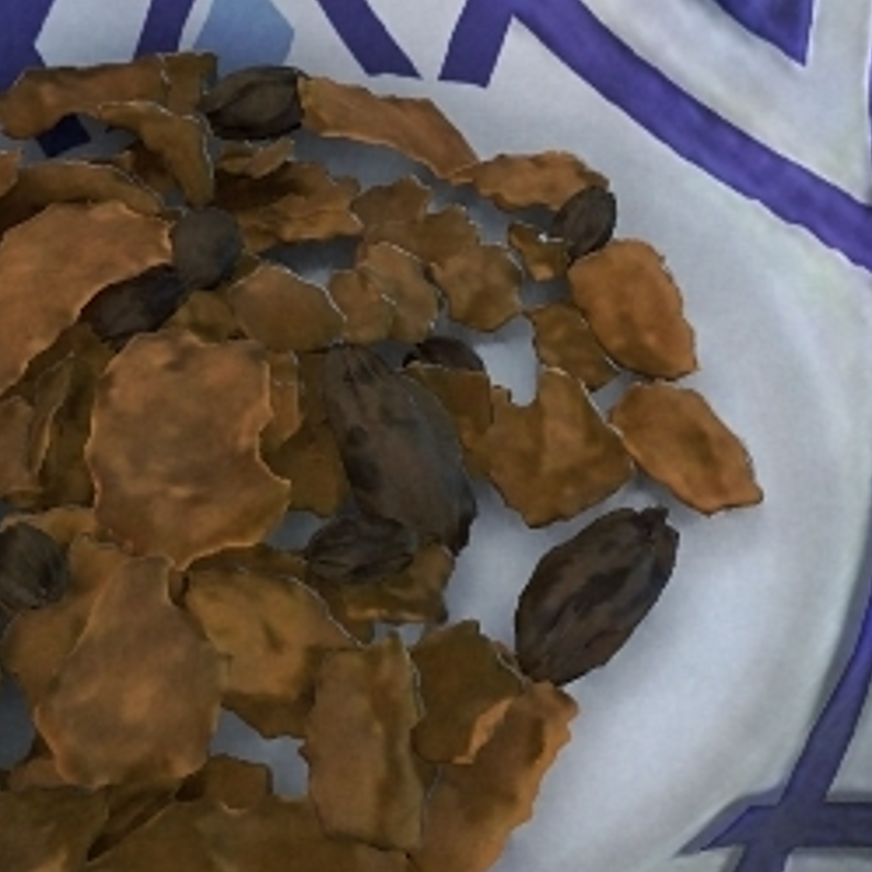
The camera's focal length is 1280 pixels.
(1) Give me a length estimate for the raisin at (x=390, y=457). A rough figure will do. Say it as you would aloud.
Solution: Two centimetres
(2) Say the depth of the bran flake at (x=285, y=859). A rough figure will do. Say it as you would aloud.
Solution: Ten centimetres
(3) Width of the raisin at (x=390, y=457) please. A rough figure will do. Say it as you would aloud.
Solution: One centimetre
